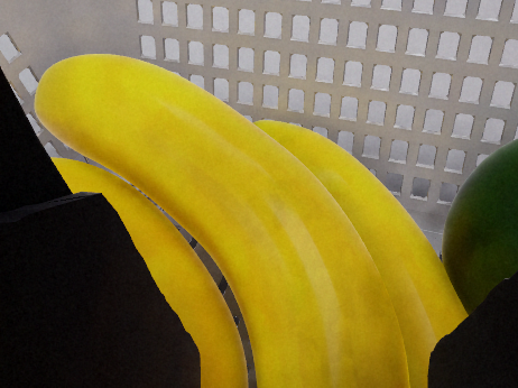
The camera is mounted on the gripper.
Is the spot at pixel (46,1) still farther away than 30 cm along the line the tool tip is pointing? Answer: Nope
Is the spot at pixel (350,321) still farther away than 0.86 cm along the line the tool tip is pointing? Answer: Yep
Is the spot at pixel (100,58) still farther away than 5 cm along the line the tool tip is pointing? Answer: Yep
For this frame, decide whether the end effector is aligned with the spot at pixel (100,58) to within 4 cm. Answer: Nope
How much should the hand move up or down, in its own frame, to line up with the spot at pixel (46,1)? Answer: 7.6 cm up
